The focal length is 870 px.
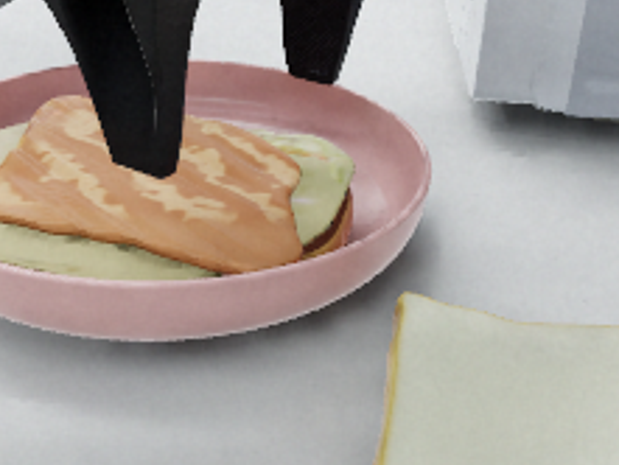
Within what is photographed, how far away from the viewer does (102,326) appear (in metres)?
0.270

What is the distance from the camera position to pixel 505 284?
339 mm

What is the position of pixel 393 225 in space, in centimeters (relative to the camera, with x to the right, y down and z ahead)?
(2.9, -0.3, 30.0)

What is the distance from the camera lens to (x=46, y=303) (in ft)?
0.876

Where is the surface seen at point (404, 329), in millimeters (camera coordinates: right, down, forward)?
(30, 29, 275)

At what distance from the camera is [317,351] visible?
297 mm

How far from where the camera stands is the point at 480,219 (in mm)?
384

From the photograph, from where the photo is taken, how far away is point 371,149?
0.402 metres

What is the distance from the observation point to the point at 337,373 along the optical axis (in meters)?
0.288

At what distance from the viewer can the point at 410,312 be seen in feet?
0.926

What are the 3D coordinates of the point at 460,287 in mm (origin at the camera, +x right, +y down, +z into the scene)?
(58, 20, 336)

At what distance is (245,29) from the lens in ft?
2.011
